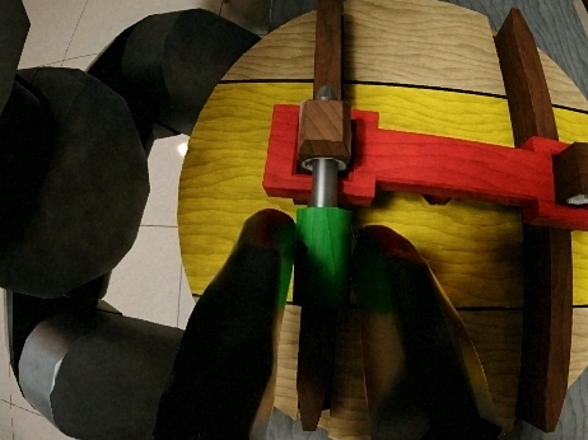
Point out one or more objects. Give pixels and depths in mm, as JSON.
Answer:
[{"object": "red wooden bar", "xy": [444, 157], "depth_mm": 107}, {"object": "batten", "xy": [541, 324], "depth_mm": 109}, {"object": "wooden board", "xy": [448, 42], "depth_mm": 148}, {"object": "peg", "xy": [326, 261], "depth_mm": 93}]

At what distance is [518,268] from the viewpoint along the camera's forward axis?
0.410 feet

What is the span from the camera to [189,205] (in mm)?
141

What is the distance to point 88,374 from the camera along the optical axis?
0.620 ft

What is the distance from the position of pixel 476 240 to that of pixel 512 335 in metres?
0.039

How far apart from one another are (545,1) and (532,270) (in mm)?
168

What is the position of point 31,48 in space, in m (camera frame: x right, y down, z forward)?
(-1.052, -0.695, 1.143)

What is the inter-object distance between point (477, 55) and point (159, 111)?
0.201m

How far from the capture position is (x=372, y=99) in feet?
0.473

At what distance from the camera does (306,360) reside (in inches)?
4.26

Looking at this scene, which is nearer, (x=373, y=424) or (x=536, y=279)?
(x=373, y=424)

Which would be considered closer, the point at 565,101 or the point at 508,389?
the point at 508,389

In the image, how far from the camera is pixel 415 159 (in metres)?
0.108

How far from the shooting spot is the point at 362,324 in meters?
0.084

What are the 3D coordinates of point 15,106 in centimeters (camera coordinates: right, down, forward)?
(-13.0, -5.4, 13.7)

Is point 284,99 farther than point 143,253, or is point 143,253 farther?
point 143,253

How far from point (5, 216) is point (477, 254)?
211 mm

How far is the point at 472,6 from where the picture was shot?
0.541ft
